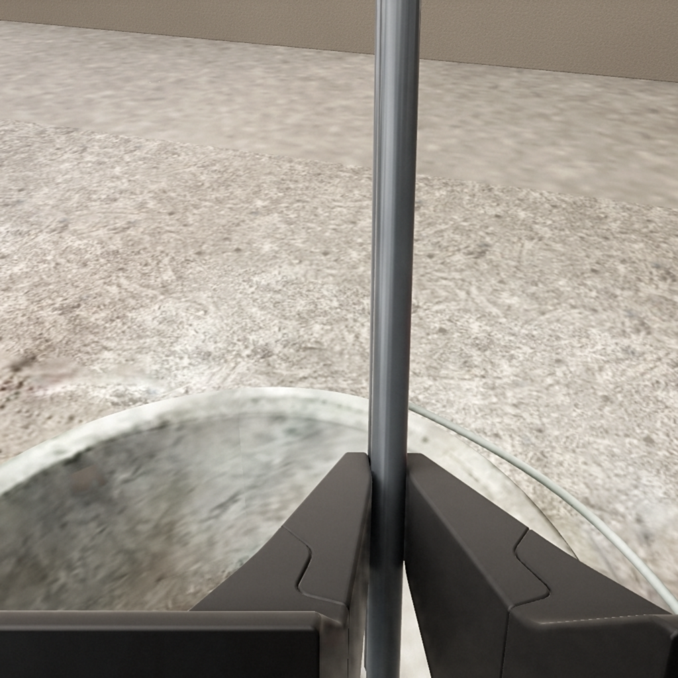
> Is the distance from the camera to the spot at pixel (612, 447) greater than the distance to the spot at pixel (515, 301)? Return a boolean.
false
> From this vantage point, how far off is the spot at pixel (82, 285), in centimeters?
80.1
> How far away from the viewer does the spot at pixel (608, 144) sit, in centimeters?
124.0
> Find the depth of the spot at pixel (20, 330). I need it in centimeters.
72.4
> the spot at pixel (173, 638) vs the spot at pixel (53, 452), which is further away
spot at pixel (53, 452)
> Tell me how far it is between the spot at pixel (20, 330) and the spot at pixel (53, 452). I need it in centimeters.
53.2
